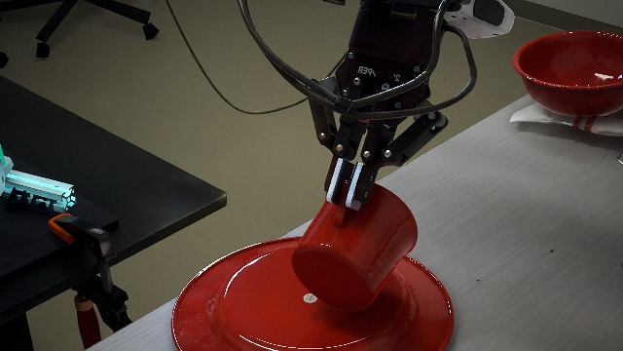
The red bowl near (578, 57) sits 57 inches from the camera.
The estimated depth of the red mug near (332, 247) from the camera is 38 inches.
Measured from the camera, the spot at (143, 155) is 60 inches away.
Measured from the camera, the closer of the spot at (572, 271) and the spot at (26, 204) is the spot at (572, 271).
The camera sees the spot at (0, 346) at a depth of 53 inches.
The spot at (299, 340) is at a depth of 39 inches.
